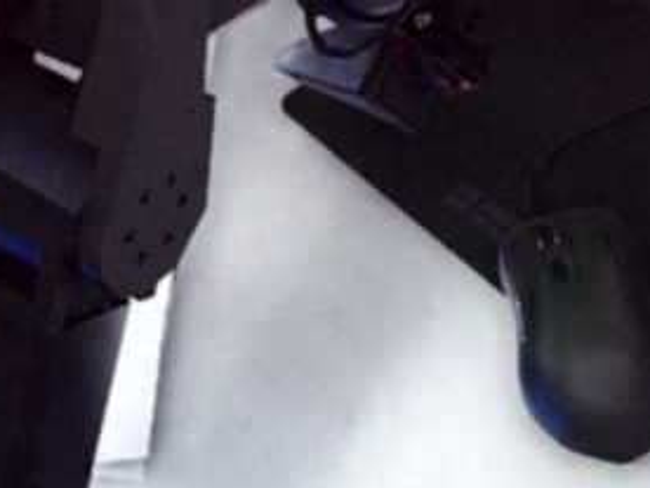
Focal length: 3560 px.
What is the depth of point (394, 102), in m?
1.443
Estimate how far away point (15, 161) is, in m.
1.127
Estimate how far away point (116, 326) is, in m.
1.177
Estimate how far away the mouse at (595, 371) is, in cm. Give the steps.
Real span ≈ 11.5 cm
Endpoints: (544, 217), (626, 463)
Apparent span = √((626 - 544)² + (463 - 217)²) = 259 px
Distance = focal length × real span / apparent span = 3560 × 11.5 / 259 = 158.1 cm
